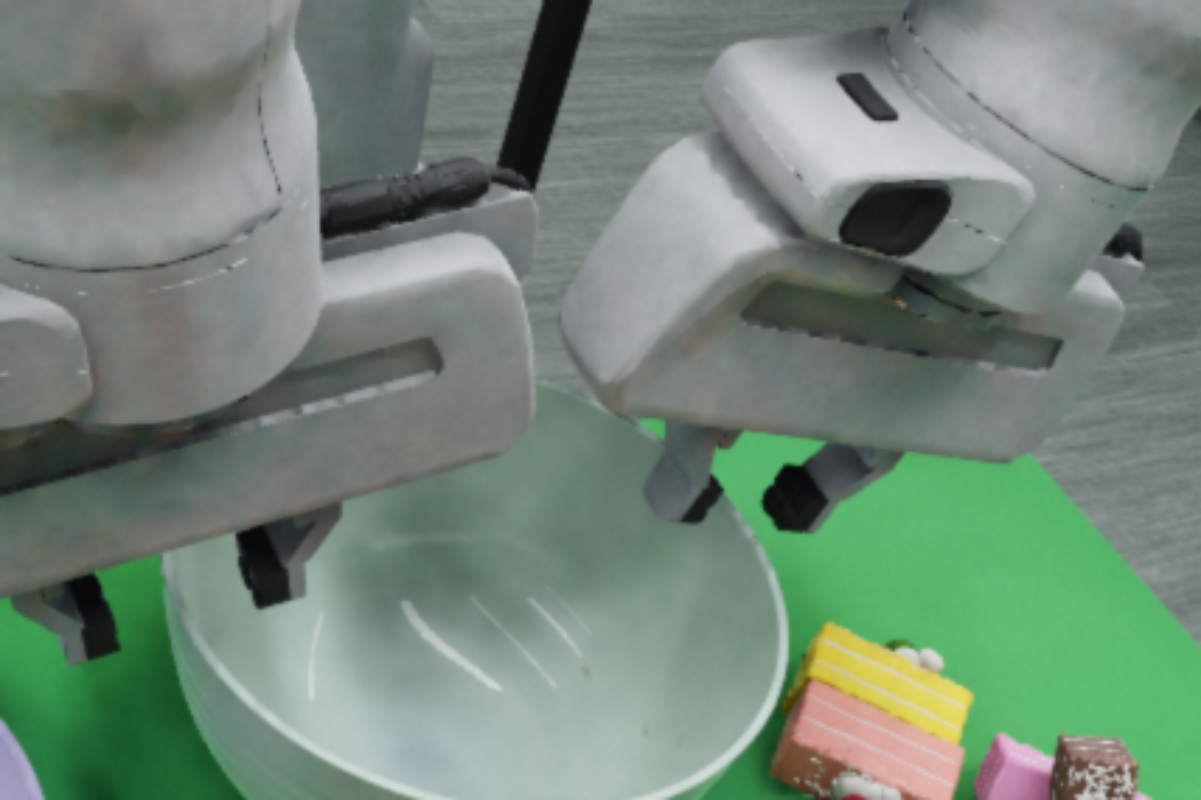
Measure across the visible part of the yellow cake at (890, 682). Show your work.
Physical size: about 6.7 cm
Opposite edges: (800, 667), (970, 696)
Apparent size = sqrt((970 - 800)^2 + (696 - 667)^2) = 172 px
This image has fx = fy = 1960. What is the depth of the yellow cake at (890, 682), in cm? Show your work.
Distance = focal length * physical size / apparent size = 1960 * 6.7 / 172 = 76.3 cm
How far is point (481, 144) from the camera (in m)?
2.267
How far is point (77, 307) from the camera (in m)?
0.409
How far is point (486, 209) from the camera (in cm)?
48.8
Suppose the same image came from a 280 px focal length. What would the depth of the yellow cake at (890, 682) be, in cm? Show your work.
Distance = focal length * physical size / apparent size = 280 * 6.7 / 172 = 10.9 cm
